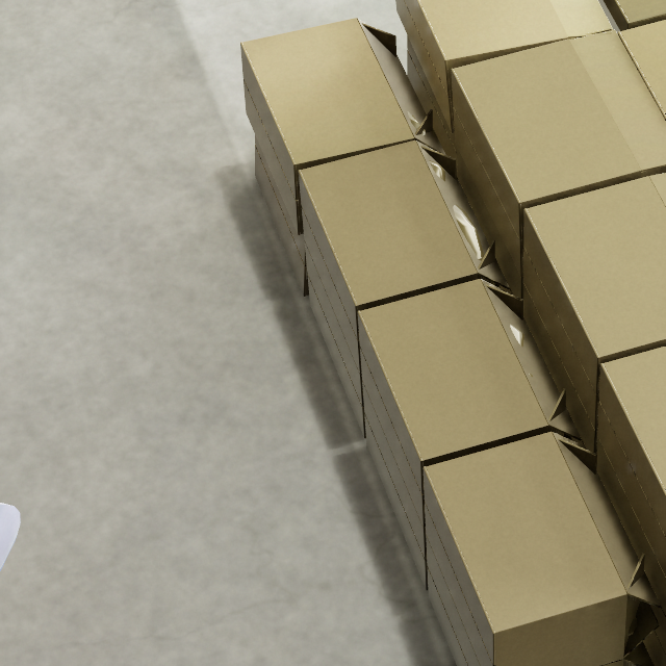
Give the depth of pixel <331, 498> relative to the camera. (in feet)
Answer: 8.0 ft.
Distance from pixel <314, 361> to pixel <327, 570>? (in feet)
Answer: 0.8 ft.
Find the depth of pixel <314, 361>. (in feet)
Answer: 8.3 ft.
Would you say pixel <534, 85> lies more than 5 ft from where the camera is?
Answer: Yep.
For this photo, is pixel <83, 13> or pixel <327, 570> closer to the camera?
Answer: Pixel <327, 570>.
